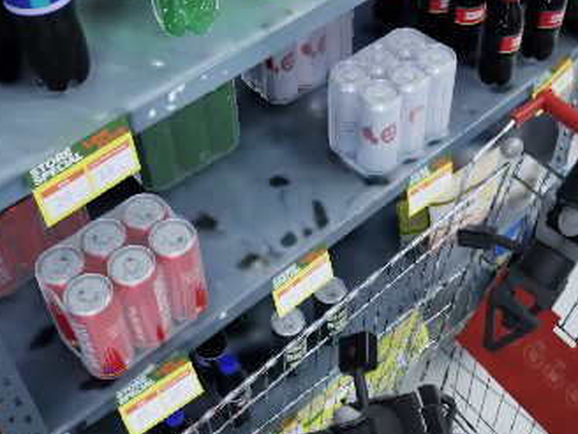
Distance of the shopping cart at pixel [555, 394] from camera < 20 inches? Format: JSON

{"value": false}

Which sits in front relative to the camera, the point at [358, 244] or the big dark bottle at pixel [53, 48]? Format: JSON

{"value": "big dark bottle at pixel [53, 48]"}

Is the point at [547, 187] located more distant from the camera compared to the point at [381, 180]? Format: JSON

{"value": true}

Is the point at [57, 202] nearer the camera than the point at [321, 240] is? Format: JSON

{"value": true}

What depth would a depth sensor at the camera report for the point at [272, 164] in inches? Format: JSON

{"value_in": 47.0}

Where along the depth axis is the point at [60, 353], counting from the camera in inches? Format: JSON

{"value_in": 38.8}

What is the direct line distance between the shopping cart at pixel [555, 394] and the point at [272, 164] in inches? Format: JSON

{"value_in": 20.6}

